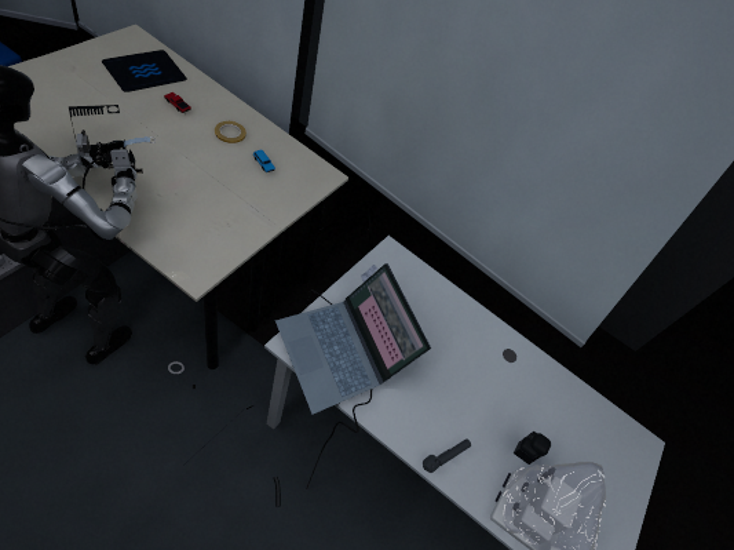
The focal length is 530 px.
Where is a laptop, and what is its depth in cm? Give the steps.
Location: (339, 345)
Edge pixels: (294, 369), (411, 309)
Apparent size = sqrt((411 - 294)^2 + (369 - 309)^2) = 131 px
Actual size: about 40.7 cm
Depth = focal length * actual size / apparent size = 530 * 40.7 / 131 = 164.7 cm
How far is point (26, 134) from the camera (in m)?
1.820
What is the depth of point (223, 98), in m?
2.197
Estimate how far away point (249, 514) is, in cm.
204.1
